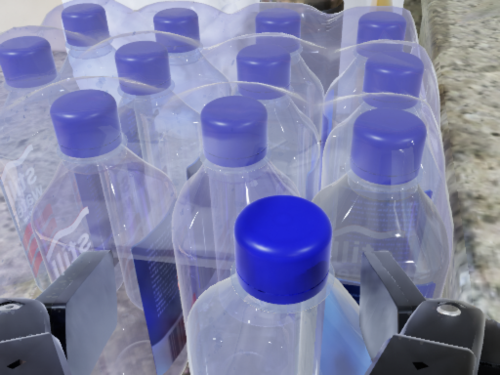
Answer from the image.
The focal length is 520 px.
What left-right and up-down translation of the end effector aligns it with the spot at (x=450, y=168), leaving depth alone?
A: left 12 centimeters and up 1 centimeter B: right 12 centimeters and up 1 centimeter
Answer: B
Calculate the gripper-frame translation, excluding approach, that aligns the gripper with the spot at (x=459, y=22).
A: right 20 centimeters and down 11 centimeters B: left 20 centimeters and up 11 centimeters C: left 20 centimeters and down 11 centimeters D: right 20 centimeters and up 11 centimeters
Answer: D
For the spot at (x=472, y=209), what's the left/right correction for the gripper?
A: right 11 centimeters B: left 11 centimeters
Answer: A
If we only count the gripper's forward direction, how far is the spot at (x=459, y=22) from the fingertips?
A: 37 centimeters B: 18 centimeters
Answer: A
How far must the end effector move forward until its tips are level with the spot at (x=450, y=168)?
A: 8 centimeters B: 15 centimeters
Answer: B
How far ahead along the tool axis is the spot at (x=472, y=209) from the TCP?
A: 11 centimeters B: 6 centimeters
Answer: A
